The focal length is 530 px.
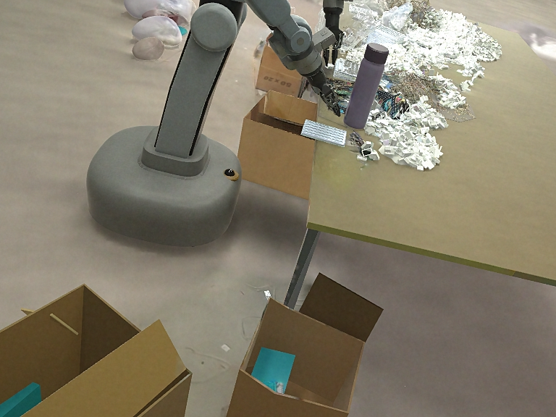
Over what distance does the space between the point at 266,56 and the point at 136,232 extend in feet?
5.678

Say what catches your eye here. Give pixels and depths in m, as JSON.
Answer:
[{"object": "plastic bag", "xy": [392, 19], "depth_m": 2.514}, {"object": "purple flask", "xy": [364, 85], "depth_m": 1.529}, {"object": "empty white tray", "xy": [318, 131], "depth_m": 1.538}]

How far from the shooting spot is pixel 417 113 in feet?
5.787

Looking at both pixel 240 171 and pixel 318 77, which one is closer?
pixel 318 77

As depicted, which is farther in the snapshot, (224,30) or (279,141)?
(279,141)

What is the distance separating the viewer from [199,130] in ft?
6.305

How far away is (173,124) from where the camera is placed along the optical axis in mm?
1882

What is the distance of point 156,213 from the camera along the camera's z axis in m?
1.889

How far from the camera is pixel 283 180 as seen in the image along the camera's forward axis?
249.2 cm

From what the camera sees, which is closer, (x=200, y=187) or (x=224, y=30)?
(x=224, y=30)

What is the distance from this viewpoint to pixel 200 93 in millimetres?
1803

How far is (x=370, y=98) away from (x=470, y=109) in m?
0.620

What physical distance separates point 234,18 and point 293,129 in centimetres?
85.8

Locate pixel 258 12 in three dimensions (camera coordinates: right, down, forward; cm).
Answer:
(-4.5, -44.7, 121.5)

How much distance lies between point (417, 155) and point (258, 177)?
1.105 metres

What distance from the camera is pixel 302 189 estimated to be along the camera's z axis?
2.493 m

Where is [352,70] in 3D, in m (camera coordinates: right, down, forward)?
(0.276, -0.508, 1.942)

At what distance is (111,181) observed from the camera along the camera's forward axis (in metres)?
1.903
